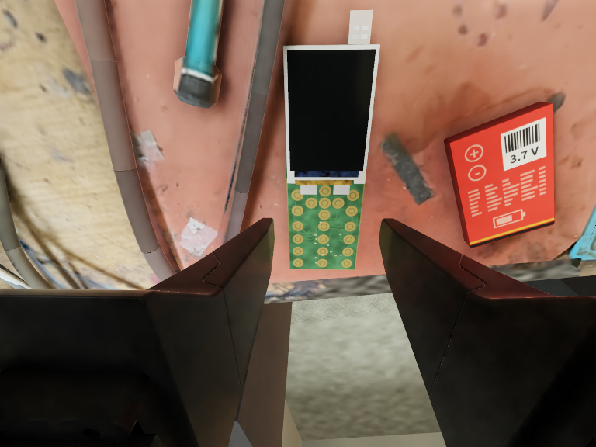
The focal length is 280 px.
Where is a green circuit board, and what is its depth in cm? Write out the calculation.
Position in the image: (310, 229)
Opposite edges: (287, 208), (362, 208)
Apparent span = 362 - 287 = 75 px
Real span: about 3.3 cm
Distance from the camera = focal length * real span / apparent span = 280 * 3.3 / 75 = 12.3 cm
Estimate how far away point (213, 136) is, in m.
0.11
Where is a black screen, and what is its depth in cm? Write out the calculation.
Position in the image: (320, 86)
Opposite edges: (285, 97), (374, 97)
Apparent span = 374 - 285 = 89 px
Real span: about 3.2 cm
Distance from the camera = focal length * real span / apparent span = 280 * 3.2 / 89 = 10.1 cm
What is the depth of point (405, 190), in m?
0.12
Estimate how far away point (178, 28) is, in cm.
9.5
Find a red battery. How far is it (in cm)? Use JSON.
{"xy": [511, 185], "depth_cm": 11.2}
